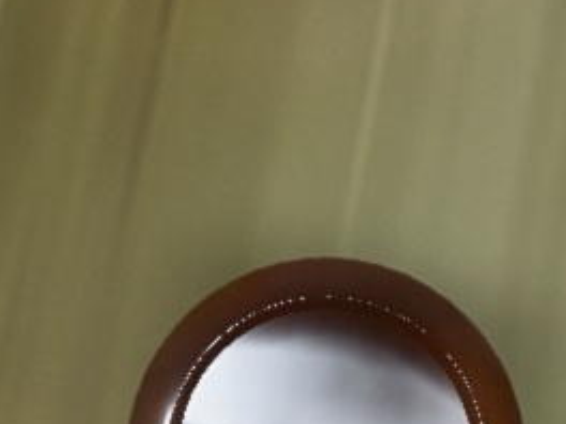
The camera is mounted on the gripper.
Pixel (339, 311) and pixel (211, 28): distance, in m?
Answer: 0.100 meters
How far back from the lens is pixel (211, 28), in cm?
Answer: 23.0 centimeters
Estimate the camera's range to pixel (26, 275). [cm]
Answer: 22.1 centimeters
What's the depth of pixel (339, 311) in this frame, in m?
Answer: 0.151 meters
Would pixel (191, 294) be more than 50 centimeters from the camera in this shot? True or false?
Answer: False
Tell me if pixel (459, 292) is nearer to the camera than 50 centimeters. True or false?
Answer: True
